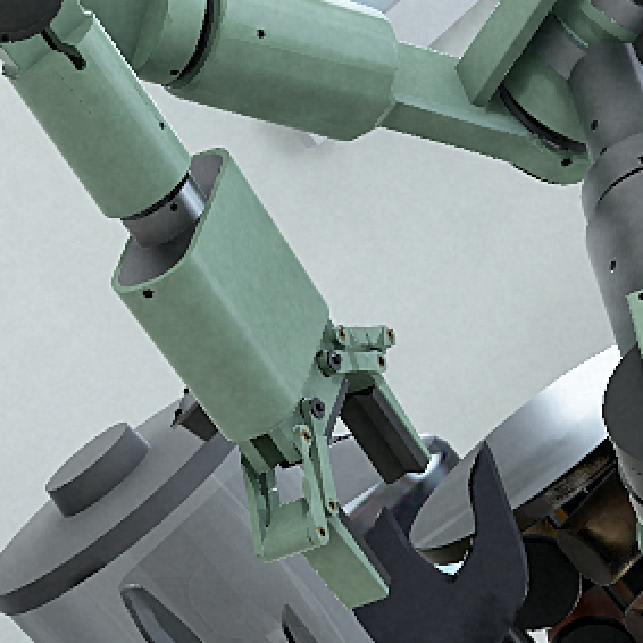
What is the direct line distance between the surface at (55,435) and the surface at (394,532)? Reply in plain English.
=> As the crow flies, the surface at (55,435) to the surface at (394,532) is 1.36 metres.
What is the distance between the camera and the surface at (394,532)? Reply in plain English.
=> The depth of the surface at (394,532) is 2.47 metres.
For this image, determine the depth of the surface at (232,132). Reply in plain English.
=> The range from the camera to the surface at (232,132) is 3.87 metres.
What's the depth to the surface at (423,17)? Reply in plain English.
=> The distance between the lens and the surface at (423,17) is 3.89 metres.
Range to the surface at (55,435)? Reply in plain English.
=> Relative to the camera, the surface at (55,435) sits at a depth of 3.81 metres.
